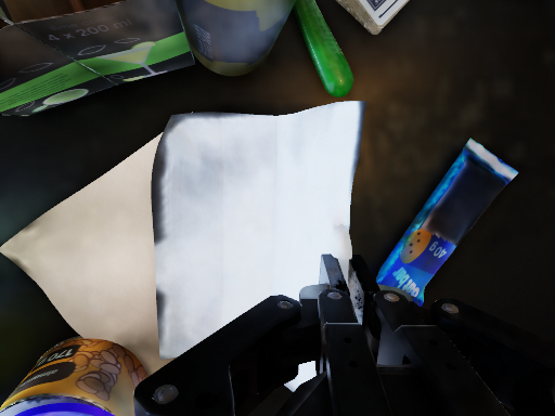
the blue snack packet at <461, 208> z distance from camera (metres) ... 0.267
the green spoon at <322, 41> z distance from camera (metres) ... 0.236
the spot at pixel <239, 366> z distance from camera (metres) ... 0.096
